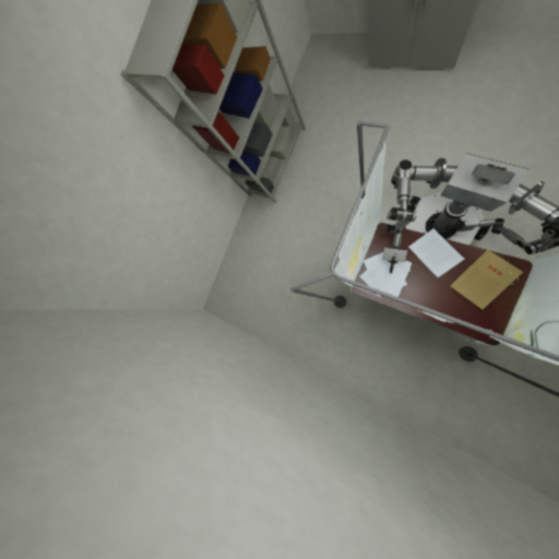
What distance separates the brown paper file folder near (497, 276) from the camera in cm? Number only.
157

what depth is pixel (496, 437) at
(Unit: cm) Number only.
204

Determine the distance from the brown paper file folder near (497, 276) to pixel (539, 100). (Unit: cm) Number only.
203

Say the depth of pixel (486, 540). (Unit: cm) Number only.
119

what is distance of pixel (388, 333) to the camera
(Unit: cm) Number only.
243

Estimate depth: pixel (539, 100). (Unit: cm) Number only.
221

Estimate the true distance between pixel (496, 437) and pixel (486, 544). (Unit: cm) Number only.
122

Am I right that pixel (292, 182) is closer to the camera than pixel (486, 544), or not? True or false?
false

